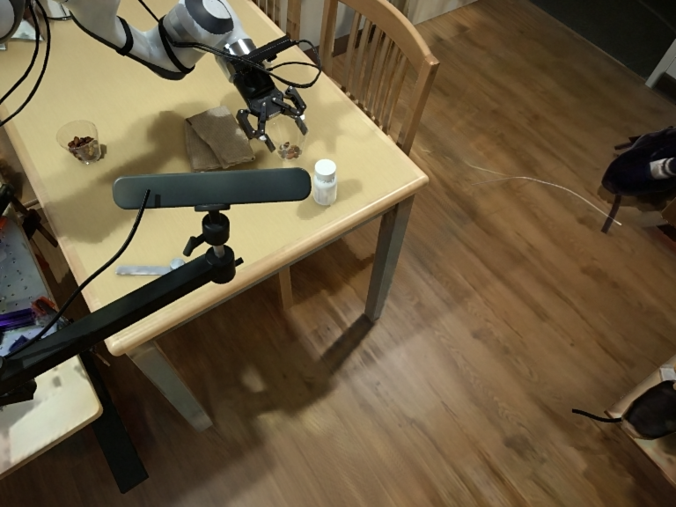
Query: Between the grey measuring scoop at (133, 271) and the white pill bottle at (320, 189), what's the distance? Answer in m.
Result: 0.41
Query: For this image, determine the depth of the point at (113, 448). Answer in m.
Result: 1.43
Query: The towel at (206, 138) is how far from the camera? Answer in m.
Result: 1.14
